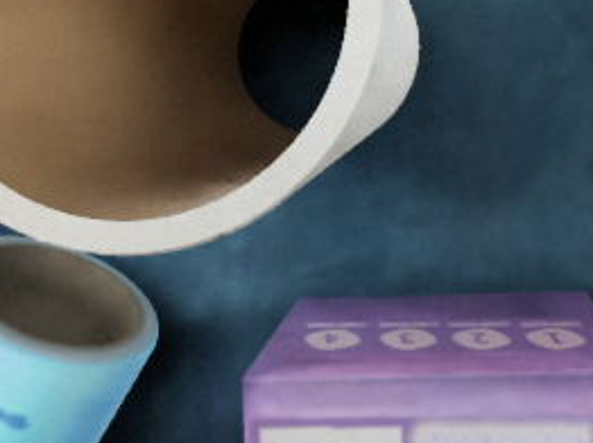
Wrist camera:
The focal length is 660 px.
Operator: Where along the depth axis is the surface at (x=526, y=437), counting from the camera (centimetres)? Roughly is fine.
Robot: Around 12 cm
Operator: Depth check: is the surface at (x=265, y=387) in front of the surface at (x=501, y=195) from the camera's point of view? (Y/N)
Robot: Y
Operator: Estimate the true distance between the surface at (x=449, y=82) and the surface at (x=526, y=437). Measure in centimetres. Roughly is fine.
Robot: Around 8 cm
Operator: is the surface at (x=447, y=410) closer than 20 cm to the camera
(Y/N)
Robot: Y
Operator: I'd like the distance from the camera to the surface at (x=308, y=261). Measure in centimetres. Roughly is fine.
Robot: Around 16 cm
